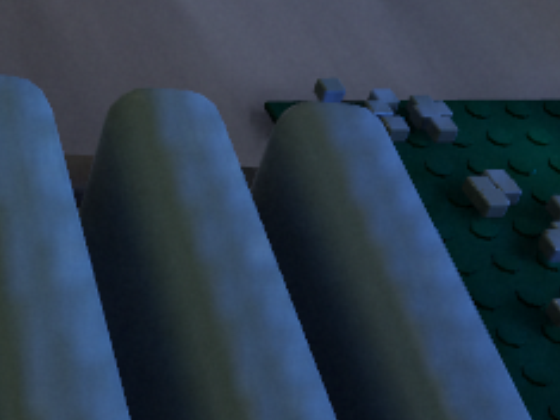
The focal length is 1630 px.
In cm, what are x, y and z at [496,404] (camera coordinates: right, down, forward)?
(2.0, 1.8, 15.6)

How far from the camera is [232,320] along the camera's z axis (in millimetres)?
154

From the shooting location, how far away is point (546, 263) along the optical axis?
0.867 feet

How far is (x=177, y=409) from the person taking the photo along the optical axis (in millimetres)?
152

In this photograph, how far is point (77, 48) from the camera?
28.1cm

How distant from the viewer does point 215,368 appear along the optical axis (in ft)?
0.490

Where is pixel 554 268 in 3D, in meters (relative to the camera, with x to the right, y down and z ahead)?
(0.042, 0.009, 0.264)

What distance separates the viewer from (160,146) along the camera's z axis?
6.84 inches

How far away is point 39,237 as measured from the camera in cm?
15.5

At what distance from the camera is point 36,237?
0.155m

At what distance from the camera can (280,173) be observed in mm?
187
